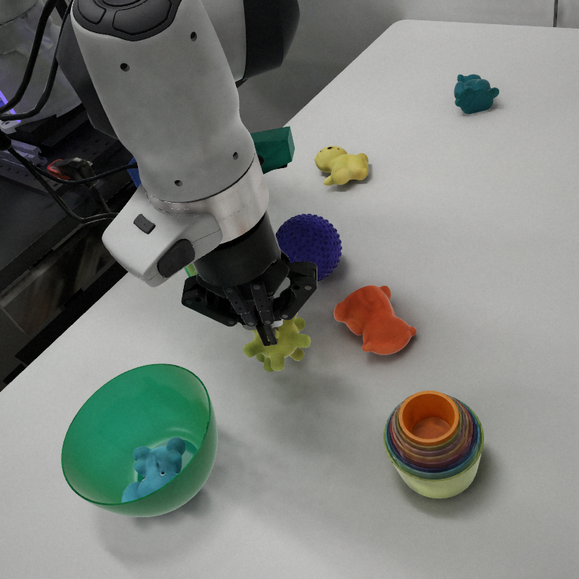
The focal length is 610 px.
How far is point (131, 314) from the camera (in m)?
0.819
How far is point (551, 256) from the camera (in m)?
0.699
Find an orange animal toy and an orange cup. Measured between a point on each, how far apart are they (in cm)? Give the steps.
Orange animal toy: at (364, 314), depth ≈ 66.1 cm
Orange cup: at (439, 424), depth ≈ 53.7 cm
Gap across the image ≈ 10.5 cm
Depth gap = 66.1 − 53.7 = 12.4 cm
Straight-line distance = √(gap across the image² + depth gap²) = √(10.5² + 12.4²) = 16.2 cm
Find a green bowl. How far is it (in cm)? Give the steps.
Pixel: (156, 400)
Edge pixels: (118, 513), (168, 364)
Size in the image = √((168 − 118)² + (513 − 364)²) = 157 px
True size ≈ 15.4 cm
Depth = focal length × true size / size in the image = 610 × 15.4 / 157 = 59.8 cm
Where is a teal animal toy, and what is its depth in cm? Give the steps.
Pixel: (470, 86)
Edge pixels: (455, 84), (491, 105)
Size in the image = √((491 − 455)² + (105 − 84)²) = 42 px
True size ≈ 6.3 cm
Depth = focal length × true size / size in the image = 610 × 6.3 / 42 = 91.5 cm
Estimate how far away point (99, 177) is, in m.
0.567
